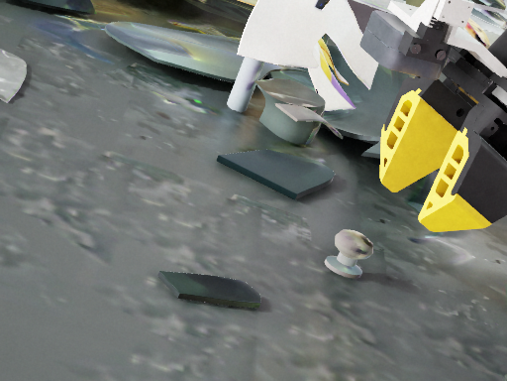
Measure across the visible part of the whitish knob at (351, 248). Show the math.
True size: about 3.0 cm
Opposite edges: (339, 274), (359, 233)
Size in pixels = sqrt((359 - 339)^2 + (274 - 233)^2) = 46 px
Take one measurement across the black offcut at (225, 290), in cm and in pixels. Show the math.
True size: about 6.1 cm
Opposite edges: (163, 282), (260, 296)
Size in pixels = sqrt((260 - 163)^2 + (296 - 282)^2) = 98 px
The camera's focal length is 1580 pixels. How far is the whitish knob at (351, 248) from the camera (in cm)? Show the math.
Distance = focal length * true size / size in pixels = 1580 * 3.0 / 46 = 103.0 cm
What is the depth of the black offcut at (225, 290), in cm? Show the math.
Distance = focal length * true size / size in pixels = 1580 * 6.1 / 98 = 98.3 cm
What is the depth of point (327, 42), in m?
1.392
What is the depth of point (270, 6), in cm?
117.7
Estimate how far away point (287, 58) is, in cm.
117.3
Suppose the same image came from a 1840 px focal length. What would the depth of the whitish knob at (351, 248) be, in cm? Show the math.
Distance = focal length * true size / size in pixels = 1840 * 3.0 / 46 = 120.0 cm
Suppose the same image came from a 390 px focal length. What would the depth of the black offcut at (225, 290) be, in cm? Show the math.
Distance = focal length * true size / size in pixels = 390 * 6.1 / 98 = 24.3 cm
